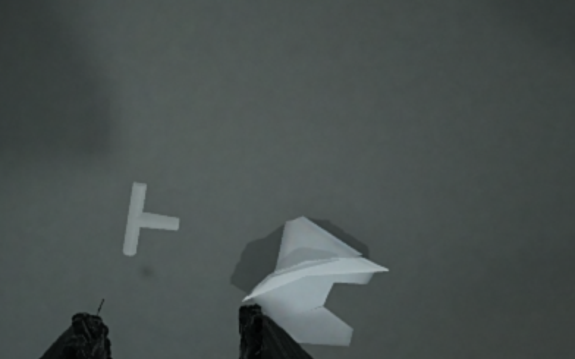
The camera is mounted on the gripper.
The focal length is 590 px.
The white paper scrap near 285,287 sits 153 mm from the camera.
The small t-shape near 144,220 sits 137 mm from the camera.
The point at 280,286 sits 152 mm from the camera.
The point at 88,320 sits 81 mm from the camera.
The point at 301,289 sits 155 mm from the camera.
